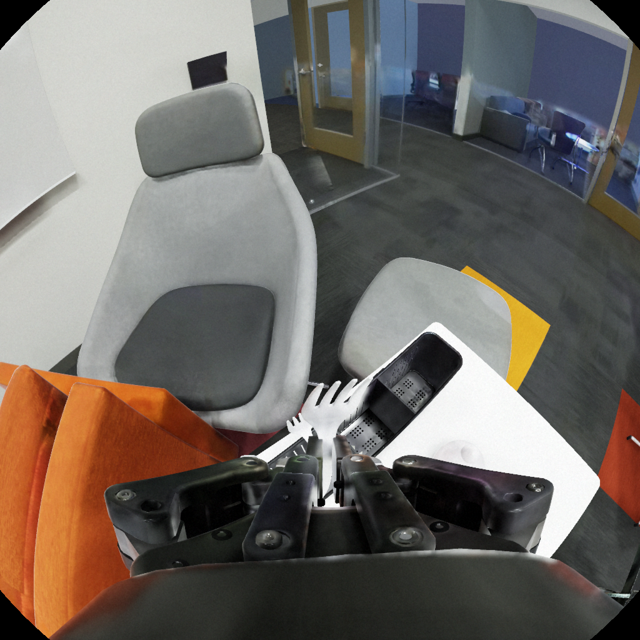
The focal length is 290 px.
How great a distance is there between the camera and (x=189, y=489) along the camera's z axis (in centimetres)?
6.9

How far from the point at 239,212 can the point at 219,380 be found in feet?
1.669

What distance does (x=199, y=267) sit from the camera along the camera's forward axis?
0.965m

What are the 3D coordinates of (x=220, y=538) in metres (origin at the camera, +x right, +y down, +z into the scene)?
(-0.023, 0.050, 0.050)

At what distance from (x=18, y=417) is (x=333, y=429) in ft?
1.563

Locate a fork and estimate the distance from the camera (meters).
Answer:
(314, 415), 0.127 meters

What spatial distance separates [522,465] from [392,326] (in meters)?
0.532

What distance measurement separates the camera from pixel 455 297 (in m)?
0.829

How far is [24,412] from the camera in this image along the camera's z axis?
25.1 centimetres

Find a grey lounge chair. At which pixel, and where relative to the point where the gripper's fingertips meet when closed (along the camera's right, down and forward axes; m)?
[235, 309], offset (-0.270, -0.103, 0.741)

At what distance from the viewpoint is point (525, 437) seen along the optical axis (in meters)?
0.334

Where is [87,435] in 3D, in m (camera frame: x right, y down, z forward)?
(-0.308, 0.154, 0.274)

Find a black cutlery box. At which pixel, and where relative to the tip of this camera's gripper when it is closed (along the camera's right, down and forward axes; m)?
(429,367), offset (0.146, -0.005, 0.229)

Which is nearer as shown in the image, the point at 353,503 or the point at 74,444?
the point at 353,503

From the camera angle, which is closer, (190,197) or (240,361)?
(240,361)

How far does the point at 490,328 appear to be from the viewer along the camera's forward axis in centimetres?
76.8

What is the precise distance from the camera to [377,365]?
2.398 feet

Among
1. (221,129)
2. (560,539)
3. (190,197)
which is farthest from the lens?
(190,197)

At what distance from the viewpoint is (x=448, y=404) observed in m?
0.385

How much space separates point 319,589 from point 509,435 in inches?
18.07
